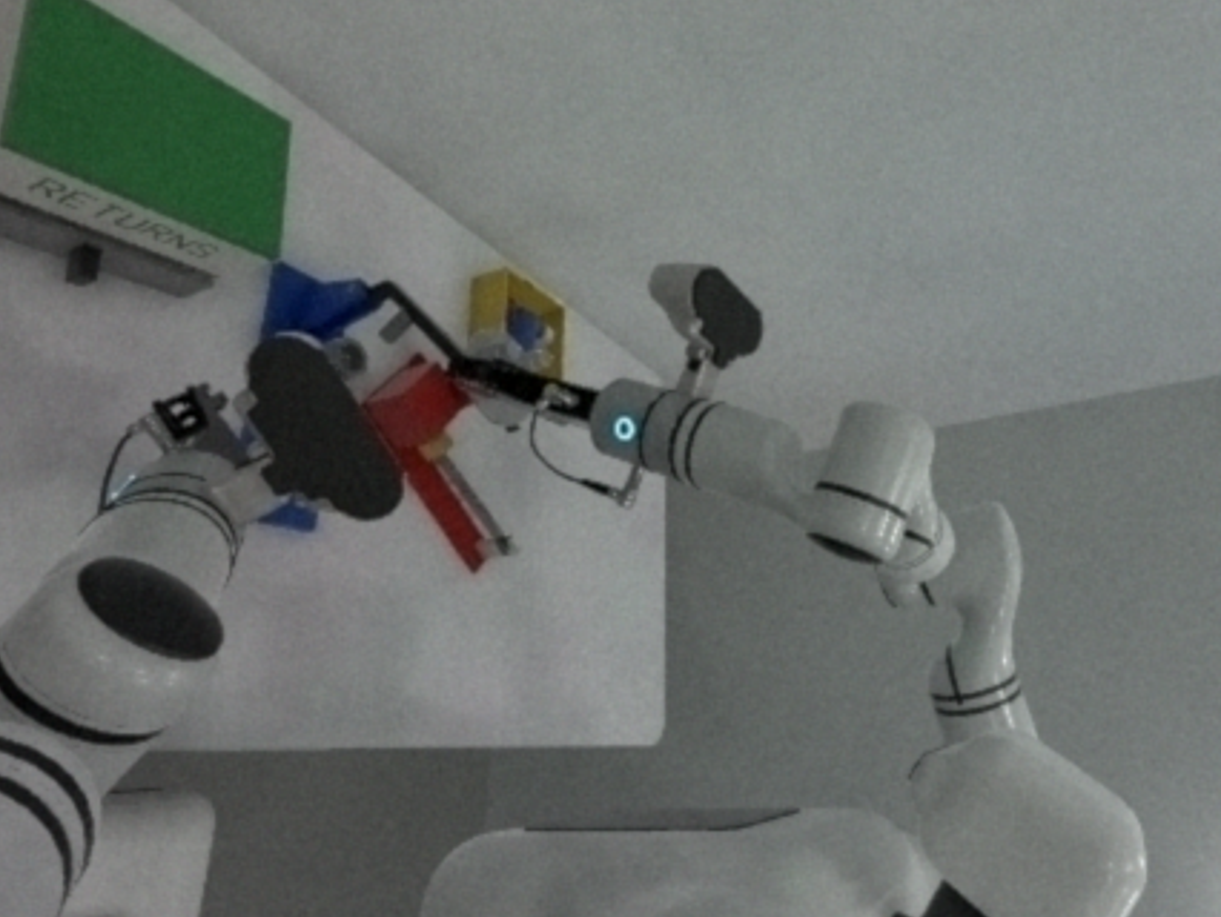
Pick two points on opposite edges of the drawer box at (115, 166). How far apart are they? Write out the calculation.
Actual size ~ 16.7 cm
Opposite edges: (61, 257), (182, 54)
Size in pixels = sqrt((182 - 61)**2 + (257 - 54)**2) = 236 px
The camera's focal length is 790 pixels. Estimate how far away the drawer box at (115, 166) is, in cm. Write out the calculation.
Depth = focal length * actual size / size in pixels = 790 * 16.7 / 236 = 55.9 cm
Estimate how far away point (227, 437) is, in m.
0.488
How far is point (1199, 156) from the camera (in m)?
0.925
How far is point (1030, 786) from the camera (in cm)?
37.7
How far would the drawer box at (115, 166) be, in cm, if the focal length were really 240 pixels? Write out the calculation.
Depth = focal length * actual size / size in pixels = 240 * 16.7 / 236 = 17.0 cm
